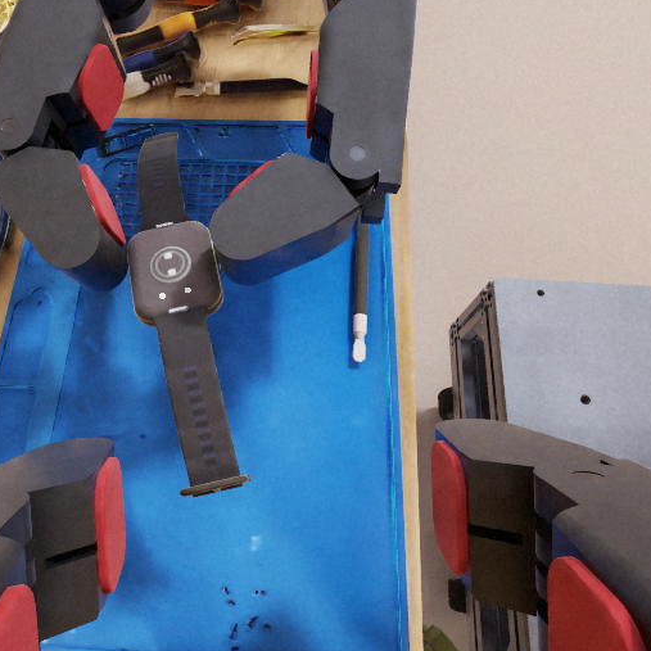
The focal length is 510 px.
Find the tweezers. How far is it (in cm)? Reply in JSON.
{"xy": [288, 31], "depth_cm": 37.2}
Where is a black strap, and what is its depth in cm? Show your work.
Position in the image: (202, 453)
Endpoints: (174, 308), (216, 491)
Size in the image = √((216 − 174)² + (491 − 308)²) = 188 px
Physical size ≈ 7.5 cm
Depth = focal length × physical size ÷ size in the image = 510 × 7.5 ÷ 188 = 20.3 cm
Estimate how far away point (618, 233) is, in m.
1.167
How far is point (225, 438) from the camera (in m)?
0.204
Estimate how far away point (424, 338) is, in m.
1.086
